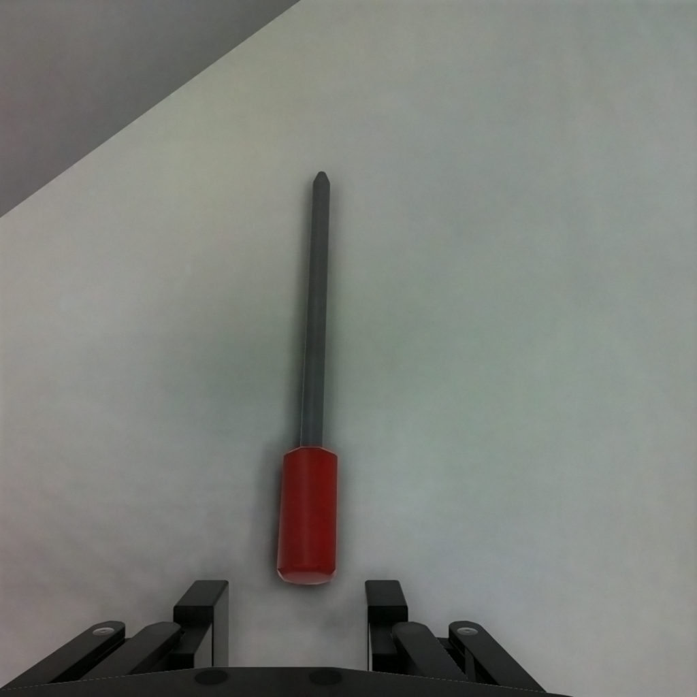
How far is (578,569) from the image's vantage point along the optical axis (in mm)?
177

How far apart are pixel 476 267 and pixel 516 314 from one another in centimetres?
2.1

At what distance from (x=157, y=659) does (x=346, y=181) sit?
0.557ft

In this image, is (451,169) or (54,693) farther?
(451,169)

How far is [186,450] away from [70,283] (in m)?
0.07

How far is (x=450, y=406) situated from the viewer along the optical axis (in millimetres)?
200

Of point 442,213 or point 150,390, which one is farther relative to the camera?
point 442,213

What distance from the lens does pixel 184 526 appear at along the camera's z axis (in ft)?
0.60

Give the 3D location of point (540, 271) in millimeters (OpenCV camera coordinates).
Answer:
(62, -25, 224)

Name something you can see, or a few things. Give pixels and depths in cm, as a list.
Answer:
- red-handled rod [306, 493]: 17.2 cm

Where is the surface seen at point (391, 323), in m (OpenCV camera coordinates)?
(0.013, -0.008, 0.214)

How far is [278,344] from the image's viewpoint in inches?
8.27

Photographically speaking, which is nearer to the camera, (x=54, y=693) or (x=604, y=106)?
(x=54, y=693)

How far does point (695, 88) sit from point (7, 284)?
0.843ft

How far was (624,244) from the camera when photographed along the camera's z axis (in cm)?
22.9

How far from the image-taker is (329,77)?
26.9 cm

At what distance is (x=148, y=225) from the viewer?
9.16 inches

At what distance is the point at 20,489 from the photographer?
0.19 metres
